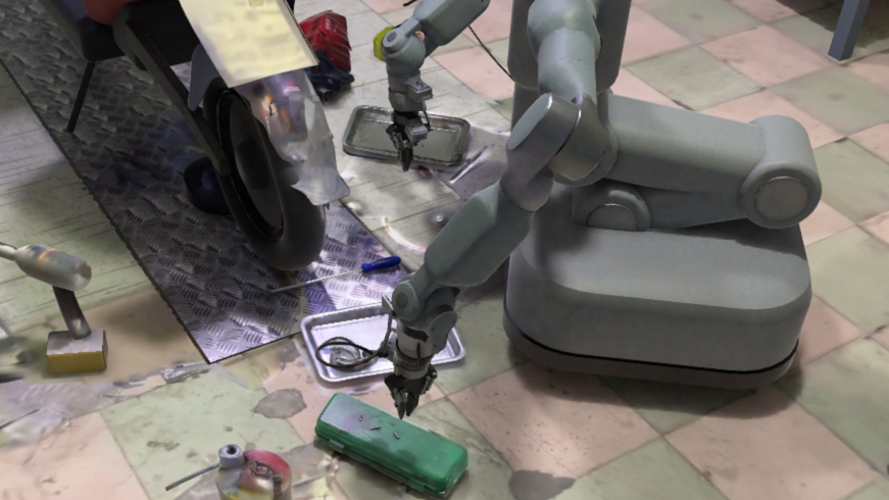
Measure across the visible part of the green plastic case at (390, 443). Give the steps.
True size ≈ 29.2 cm
Edges: (323, 410), (460, 477)
Apparent size = √((460 − 323)² + (477 − 410)²) = 153 px
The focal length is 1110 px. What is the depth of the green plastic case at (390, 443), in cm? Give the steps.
Depth = focal length × true size ÷ apparent size = 1110 × 29.2 ÷ 153 = 211.8 cm
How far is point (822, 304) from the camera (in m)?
2.520
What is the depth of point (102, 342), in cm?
221.0
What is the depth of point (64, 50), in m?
3.159
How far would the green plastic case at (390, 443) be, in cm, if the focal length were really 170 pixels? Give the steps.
Depth = focal length × true size ÷ apparent size = 170 × 29.2 ÷ 153 = 32.4 cm
